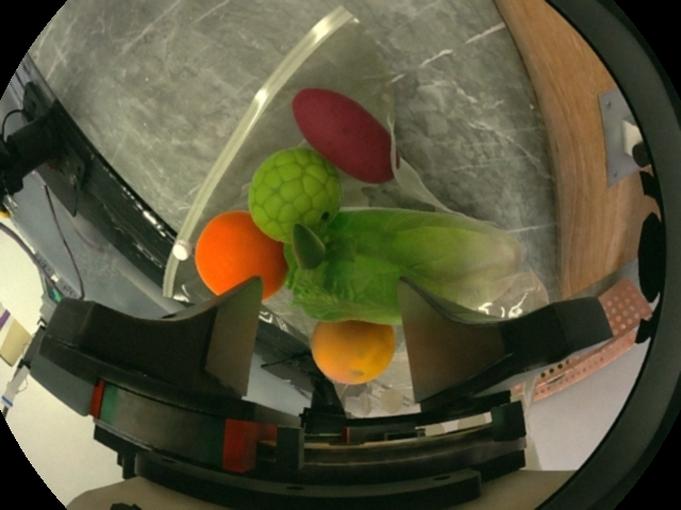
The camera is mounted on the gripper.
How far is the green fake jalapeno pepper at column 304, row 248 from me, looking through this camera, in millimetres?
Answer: 146 millimeters
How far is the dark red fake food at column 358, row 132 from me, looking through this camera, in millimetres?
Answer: 135 millimeters
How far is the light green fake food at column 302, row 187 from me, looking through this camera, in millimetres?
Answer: 144 millimeters
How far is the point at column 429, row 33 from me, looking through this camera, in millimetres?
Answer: 123 millimeters
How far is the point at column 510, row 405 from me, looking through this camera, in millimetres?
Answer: 27 millimeters
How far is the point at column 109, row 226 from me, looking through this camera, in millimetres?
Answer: 251 millimeters
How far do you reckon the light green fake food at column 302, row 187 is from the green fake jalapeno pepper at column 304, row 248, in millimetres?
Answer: 35 millimeters
